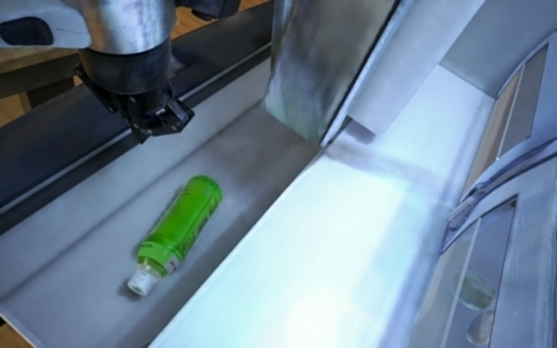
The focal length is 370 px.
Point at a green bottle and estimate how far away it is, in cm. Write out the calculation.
Position in the image: (168, 234)
Opposite edges: (147, 273), (215, 181)
Size in the image = √((215 - 147)² + (273 - 181)²) = 114 px
Physical size ≈ 17.4 cm
Depth = focal length · physical size / size in the image = 370 · 17.4 / 114 = 56.5 cm
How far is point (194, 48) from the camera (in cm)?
62.4
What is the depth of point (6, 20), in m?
0.230
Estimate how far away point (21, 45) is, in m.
0.248
